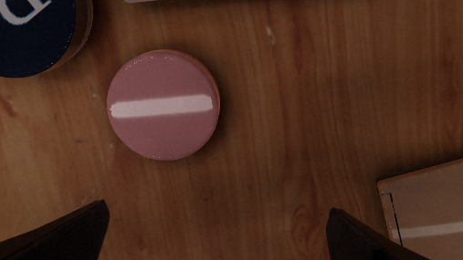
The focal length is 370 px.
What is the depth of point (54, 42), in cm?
16.4
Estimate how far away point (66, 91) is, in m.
0.197
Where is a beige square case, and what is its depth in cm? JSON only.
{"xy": [461, 230], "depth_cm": 20.3}
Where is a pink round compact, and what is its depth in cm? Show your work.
Location: (172, 116)
Edge pixels: (106, 104), (219, 104)
Size in the image = 219 - 106 = 113 px
Physical size ≈ 5.5 cm
Depth = focal length * physical size / size in the image = 370 * 5.5 / 113 = 18.0 cm
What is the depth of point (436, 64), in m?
0.189
